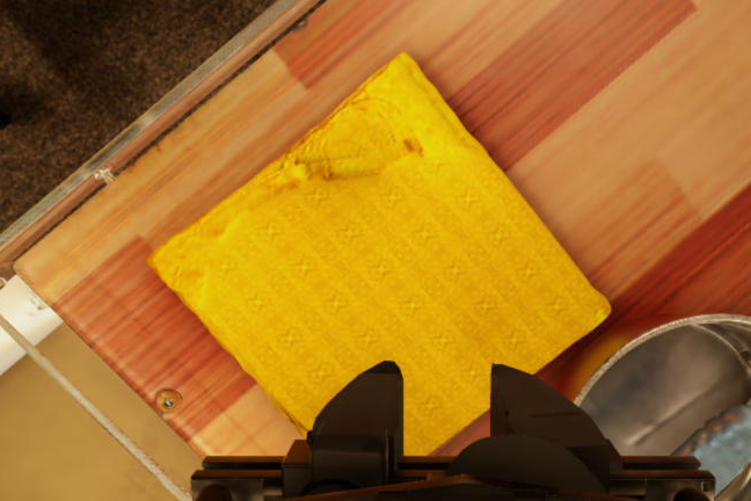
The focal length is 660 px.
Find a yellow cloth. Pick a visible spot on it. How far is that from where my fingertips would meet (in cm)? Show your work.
Where the fingertips would meet: pixel (446, 409), depth ~ 17.2 cm
Yellow cloth: pixel (393, 182), depth ~ 20.6 cm
Forward = object depth - fingertip depth = 20.6 - 17.2 = 3.4 cm
Right of the fingertips ~ -1.5 cm
Down from the fingertips ~ -6.2 cm
Total distance = sqrt(forward**2 + right**2 + down**2) = sqrt(3.4**2 + (-1.5)**2 + (-6.2)**2) = 7.2 cm
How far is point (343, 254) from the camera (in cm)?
20.6
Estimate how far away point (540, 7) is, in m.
0.210
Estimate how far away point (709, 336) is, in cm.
23.0
